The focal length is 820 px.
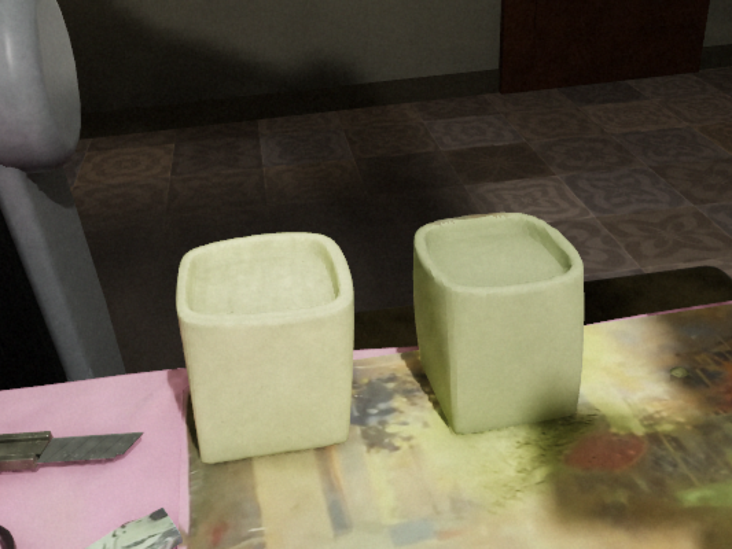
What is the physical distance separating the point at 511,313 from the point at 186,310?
0.156 metres

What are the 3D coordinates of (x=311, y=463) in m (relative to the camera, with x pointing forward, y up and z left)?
(0.430, -0.098, 0.029)

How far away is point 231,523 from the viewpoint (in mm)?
397

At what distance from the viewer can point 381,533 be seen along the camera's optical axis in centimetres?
38.7

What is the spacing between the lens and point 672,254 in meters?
2.021

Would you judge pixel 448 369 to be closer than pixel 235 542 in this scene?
No

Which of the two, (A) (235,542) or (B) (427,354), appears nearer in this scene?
(A) (235,542)

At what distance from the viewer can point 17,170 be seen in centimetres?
58.2

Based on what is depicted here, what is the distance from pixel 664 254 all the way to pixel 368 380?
5.599 ft

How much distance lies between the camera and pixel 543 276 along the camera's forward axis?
1.385ft

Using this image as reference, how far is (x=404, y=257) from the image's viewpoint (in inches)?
81.63

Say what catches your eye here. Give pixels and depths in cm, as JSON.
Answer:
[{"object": "pale green container", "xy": [501, 265], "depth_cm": 43.4}]

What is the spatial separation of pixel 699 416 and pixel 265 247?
0.834 feet

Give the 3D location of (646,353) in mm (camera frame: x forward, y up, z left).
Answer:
(499, -48, -171)

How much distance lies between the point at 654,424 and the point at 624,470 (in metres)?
0.042

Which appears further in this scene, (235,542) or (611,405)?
(611,405)

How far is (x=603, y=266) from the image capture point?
198.5 cm

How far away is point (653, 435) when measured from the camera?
1.427ft
